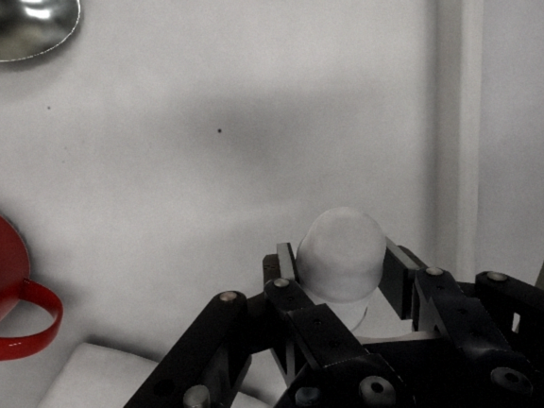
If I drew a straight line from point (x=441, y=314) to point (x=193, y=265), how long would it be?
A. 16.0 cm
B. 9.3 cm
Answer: A. 16.0 cm
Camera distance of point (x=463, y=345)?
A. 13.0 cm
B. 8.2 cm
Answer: B. 8.2 cm
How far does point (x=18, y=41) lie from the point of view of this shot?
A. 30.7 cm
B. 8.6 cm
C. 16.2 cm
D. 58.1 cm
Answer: C. 16.2 cm
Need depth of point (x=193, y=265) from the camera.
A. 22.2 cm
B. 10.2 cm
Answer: A. 22.2 cm
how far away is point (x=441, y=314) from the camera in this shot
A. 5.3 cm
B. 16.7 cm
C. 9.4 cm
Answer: C. 9.4 cm
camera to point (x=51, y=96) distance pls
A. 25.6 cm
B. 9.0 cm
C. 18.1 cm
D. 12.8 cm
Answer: C. 18.1 cm
